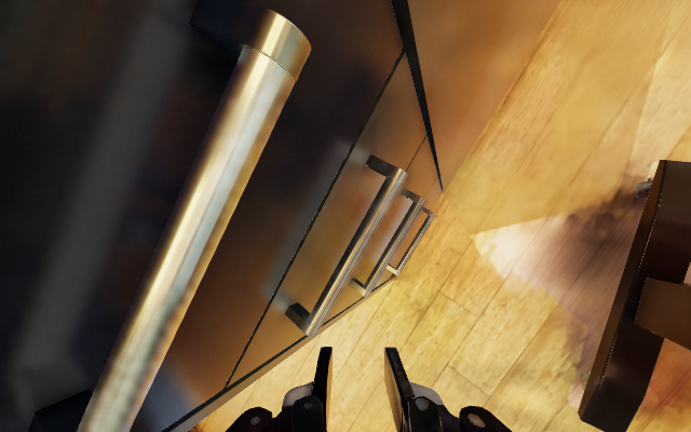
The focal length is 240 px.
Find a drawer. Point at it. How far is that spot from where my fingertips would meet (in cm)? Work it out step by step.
Where the fingertips would meet: at (358, 362), depth ≈ 14.2 cm
Drawer: at (368, 192), depth ≈ 25.5 cm
Ahead = object depth - fingertip depth = 25.5 - 14.2 = 11.3 cm
Right of the fingertips ≈ 1.6 cm
Down from the fingertips ≈ -11.0 cm
Total distance = √(ahead² + right² + down²) = √(11.3² + 1.6² + (-11.0)²) = 15.9 cm
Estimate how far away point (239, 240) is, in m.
0.14
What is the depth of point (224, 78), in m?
0.09
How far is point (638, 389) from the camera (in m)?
0.50
